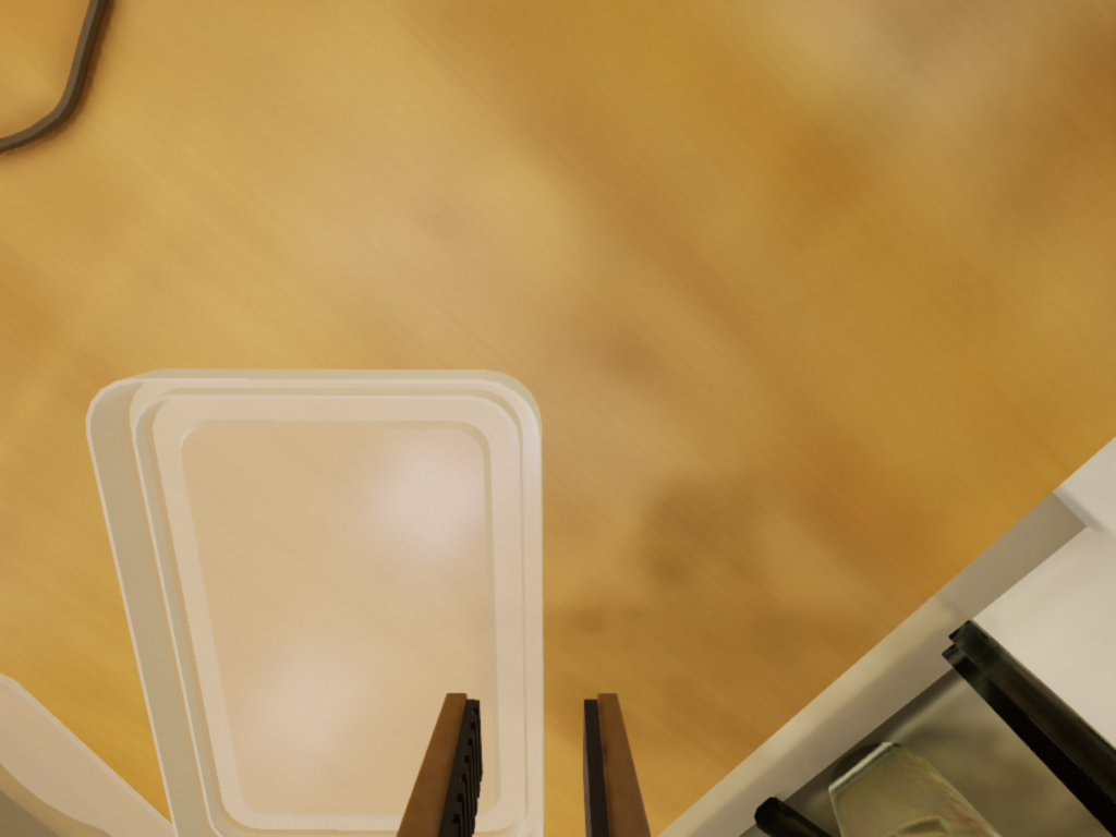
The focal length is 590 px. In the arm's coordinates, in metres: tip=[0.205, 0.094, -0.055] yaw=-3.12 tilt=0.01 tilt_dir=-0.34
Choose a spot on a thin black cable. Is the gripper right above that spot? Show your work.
Thin black cable: pixel (76, 79)
Spot straight below the gripper: (537, 651)
Gap right in the picture: about -0.101 m
Gap up in the picture: about 0.141 m
Picture right, in the arm's axes = (cos(yaw), sin(yaw)) = (cos(-3.12), sin(-3.12)) = (-1.000, -0.022)
Picture up, in the arm's axes = (-sin(yaw), cos(yaw)) = (0.022, -1.000)
Move = gap right * picture right + gap up * picture up = -0.101 * (-1.000, -0.022) + 0.141 * (0.022, -1.000) = (0.104, -0.139) m
Goal = tip + move = (0.205, 0.094) + (0.104, -0.139) = (0.309, -0.045) m
Distance to move = sqrt(0.104^2 + (-0.139)^2) = 0.174 m
Lined up (within 0.02 m)? 0.174 >= 0.02, so no
